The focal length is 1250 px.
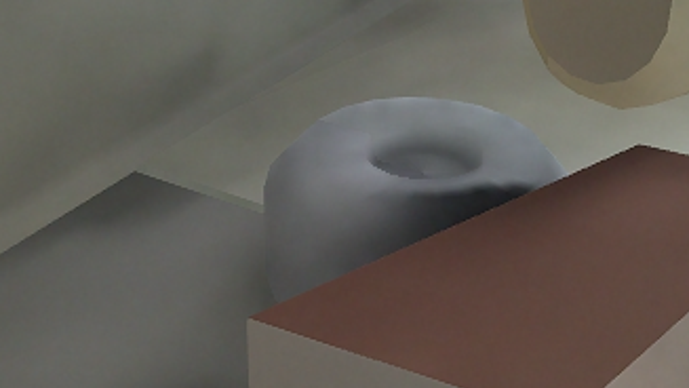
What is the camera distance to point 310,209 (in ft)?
0.87

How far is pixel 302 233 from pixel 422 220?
2.6cm

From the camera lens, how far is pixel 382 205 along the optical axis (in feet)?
0.85

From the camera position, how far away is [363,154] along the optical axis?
278mm

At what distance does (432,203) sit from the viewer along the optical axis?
0.26 meters

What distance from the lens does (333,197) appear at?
264mm

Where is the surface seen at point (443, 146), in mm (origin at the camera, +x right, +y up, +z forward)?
(23, 11, 293)

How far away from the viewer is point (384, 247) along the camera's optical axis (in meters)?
0.26

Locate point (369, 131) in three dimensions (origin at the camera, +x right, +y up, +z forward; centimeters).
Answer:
(0.6, 1.4, 28.8)

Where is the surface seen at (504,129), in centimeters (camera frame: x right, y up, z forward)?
(3.7, 1.5, 29.1)

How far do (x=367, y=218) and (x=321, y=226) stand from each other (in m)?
0.01

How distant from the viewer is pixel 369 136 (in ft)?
0.94

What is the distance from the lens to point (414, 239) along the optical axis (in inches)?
10.07

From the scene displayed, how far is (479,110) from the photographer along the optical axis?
0.30 m
